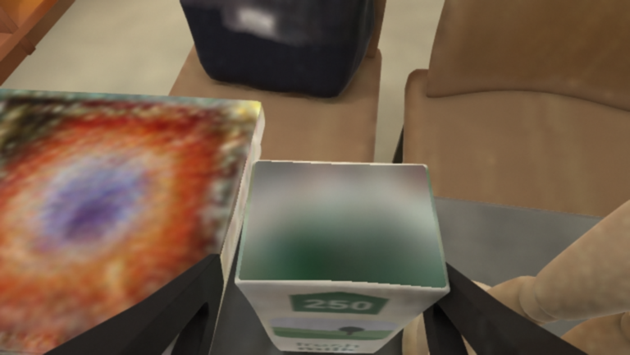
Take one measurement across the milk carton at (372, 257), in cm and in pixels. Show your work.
Actual size: about 5.2 cm
Opposite edges: (238, 254), (445, 260)
Size in the image = sqrt((445 - 238)^2 + (260 - 254)^2) = 207 px
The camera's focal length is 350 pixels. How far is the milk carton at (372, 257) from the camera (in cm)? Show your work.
Depth = focal length * actual size / size in the image = 350 * 5.2 / 207 = 8.8 cm
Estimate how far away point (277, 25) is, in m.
0.592
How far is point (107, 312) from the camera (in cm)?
16.1
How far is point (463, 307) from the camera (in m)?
0.079
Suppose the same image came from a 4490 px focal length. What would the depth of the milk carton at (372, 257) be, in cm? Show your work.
Depth = focal length * actual size / size in the image = 4490 * 5.2 / 207 = 112.8 cm
